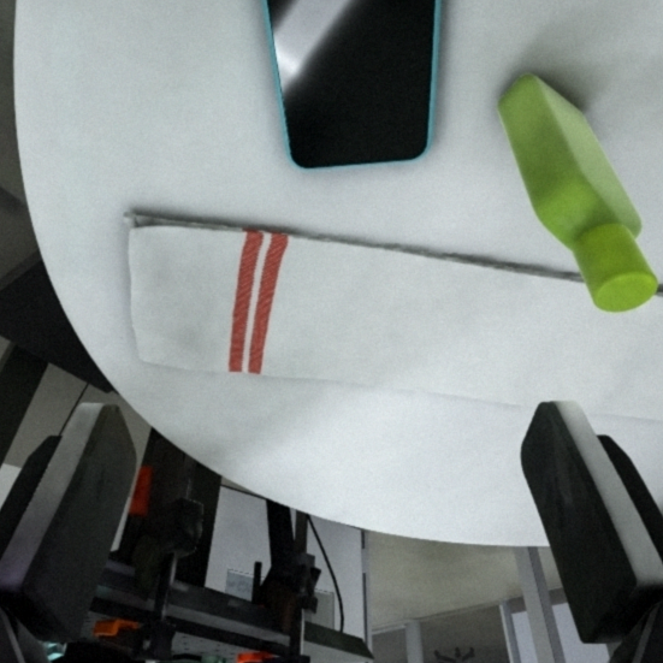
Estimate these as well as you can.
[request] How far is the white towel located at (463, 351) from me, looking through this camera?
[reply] 381 mm
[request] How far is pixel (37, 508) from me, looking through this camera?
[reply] 83 mm
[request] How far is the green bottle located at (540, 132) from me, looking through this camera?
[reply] 201 mm
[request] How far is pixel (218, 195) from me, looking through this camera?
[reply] 280 mm
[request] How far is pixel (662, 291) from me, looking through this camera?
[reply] 337 mm
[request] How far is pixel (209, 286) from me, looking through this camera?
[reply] 329 mm
